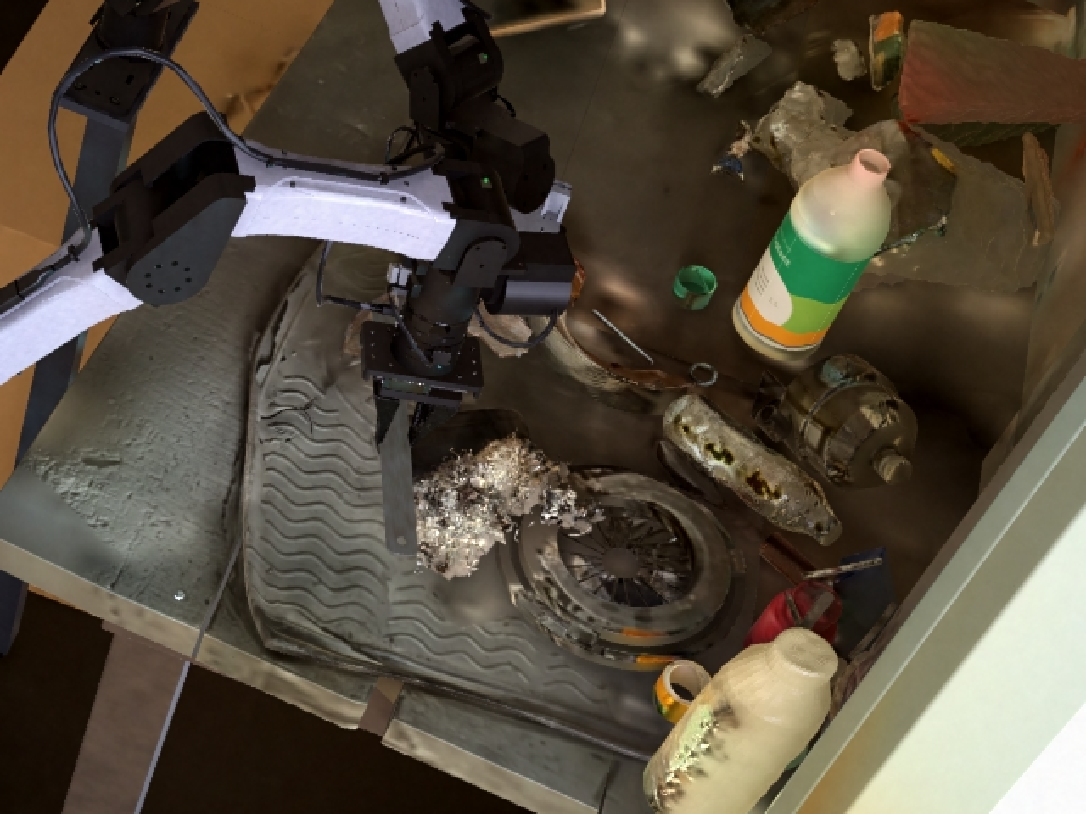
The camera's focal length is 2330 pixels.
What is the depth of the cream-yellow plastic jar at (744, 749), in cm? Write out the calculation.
True span ≈ 9.4 cm
Edge pixels: (690, 704), (778, 777)
Apparent span = √((778 - 690)² + (777 - 704)²) = 114 px
Distance from the camera = focal length × true span / apparent span = 2330 × 9.4 / 114 = 192.1 cm
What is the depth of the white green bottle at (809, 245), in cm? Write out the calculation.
True span ≈ 9.3 cm
Edge pixels: (779, 228), (860, 276)
Apparent span = √((860 - 779)² + (276 - 228)²) = 94 px
Distance from the camera = focal length × true span / apparent span = 2330 × 9.3 / 94 = 230.5 cm
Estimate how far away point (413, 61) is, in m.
2.043
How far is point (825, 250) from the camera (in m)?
2.251
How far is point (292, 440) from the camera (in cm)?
211.7
